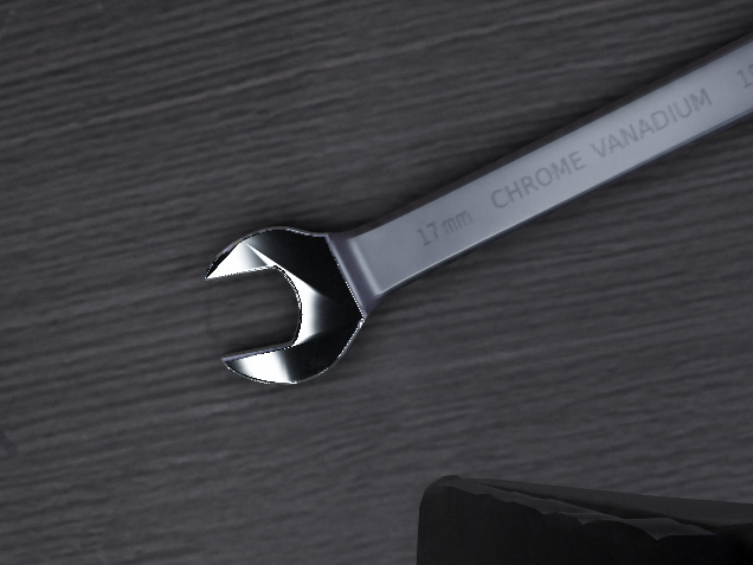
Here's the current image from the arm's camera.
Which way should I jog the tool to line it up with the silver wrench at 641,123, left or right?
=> Right.
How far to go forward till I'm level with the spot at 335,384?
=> 13.6 cm.
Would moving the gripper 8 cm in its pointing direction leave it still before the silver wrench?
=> Yes.
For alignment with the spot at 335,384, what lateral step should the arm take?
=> 2.4 cm to the right.
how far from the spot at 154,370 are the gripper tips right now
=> 17.8 cm.
